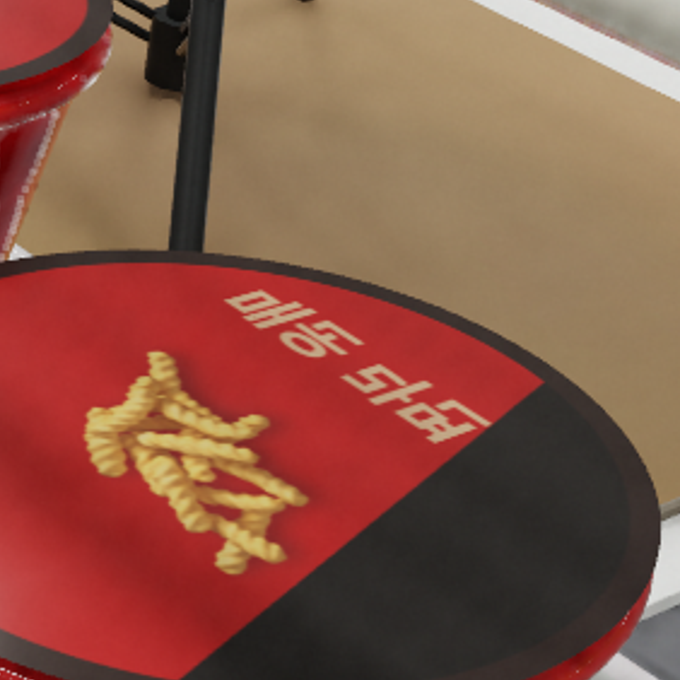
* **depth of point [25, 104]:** 42.7 cm
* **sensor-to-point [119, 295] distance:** 40.1 cm
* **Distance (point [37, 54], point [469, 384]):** 10.6 cm
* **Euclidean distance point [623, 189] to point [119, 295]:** 136.4 cm
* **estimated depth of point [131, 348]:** 38.5 cm
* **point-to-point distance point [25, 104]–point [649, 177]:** 137.3 cm
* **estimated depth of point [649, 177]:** 176.8 cm
